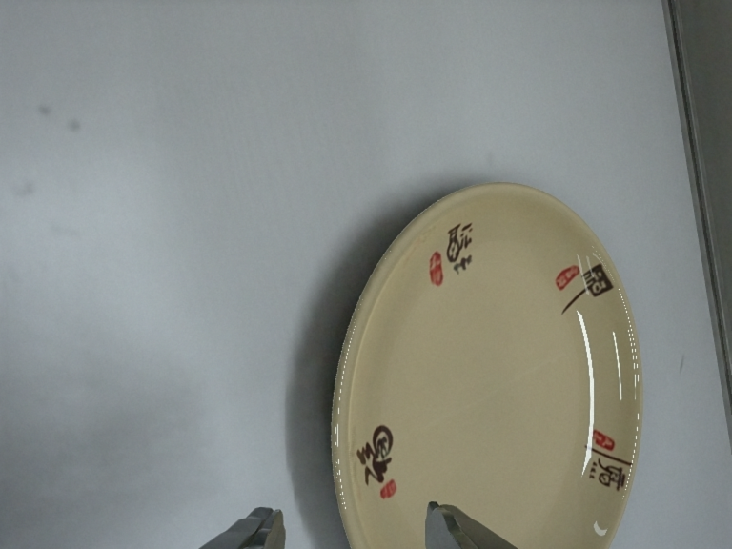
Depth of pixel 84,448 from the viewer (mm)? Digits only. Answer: 147
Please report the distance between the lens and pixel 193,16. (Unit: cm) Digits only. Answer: 16.7
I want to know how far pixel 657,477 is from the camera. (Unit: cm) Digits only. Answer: 29.5
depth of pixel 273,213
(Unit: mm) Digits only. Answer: 179
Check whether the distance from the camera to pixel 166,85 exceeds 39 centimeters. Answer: Nope.
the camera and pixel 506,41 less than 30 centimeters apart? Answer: Yep.
